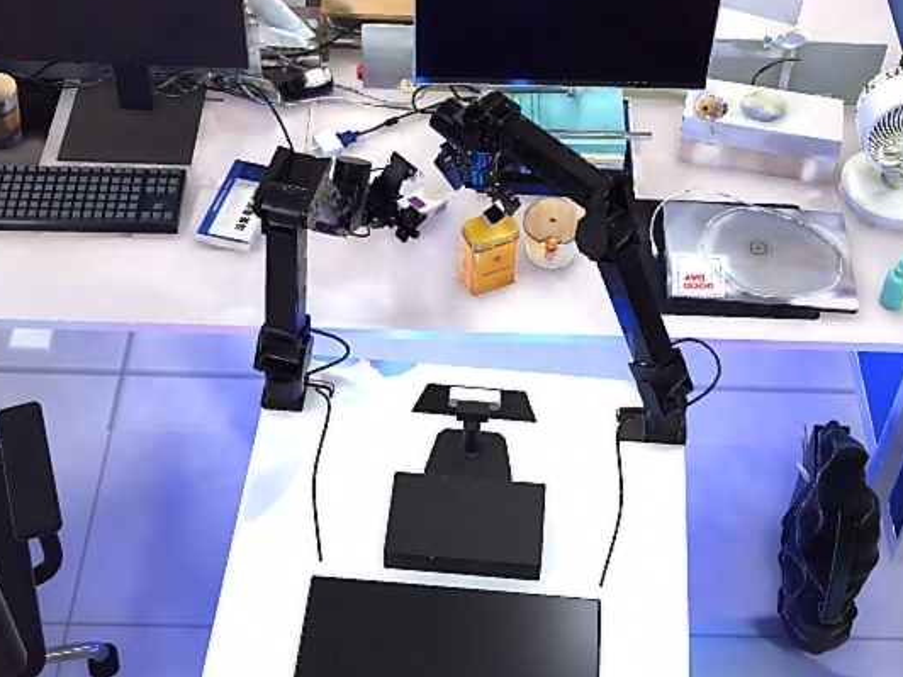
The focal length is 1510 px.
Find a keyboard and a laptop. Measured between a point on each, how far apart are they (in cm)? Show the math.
Keyboard: pixel (68, 187), depth ≈ 267.9 cm
Laptop: pixel (778, 241), depth ≈ 269.9 cm
Offset across the image ≈ 126.3 cm
Depth offset = 269.9 - 267.9 = 2.0 cm
Straight-line distance = √(offset across the image² + depth offset²) = √(126.3² + 2.0²) = 126.3 cm
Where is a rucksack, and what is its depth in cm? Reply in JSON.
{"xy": [837, 496], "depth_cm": 266.8}
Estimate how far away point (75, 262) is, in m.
2.608
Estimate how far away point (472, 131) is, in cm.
230.3
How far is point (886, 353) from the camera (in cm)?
320.0
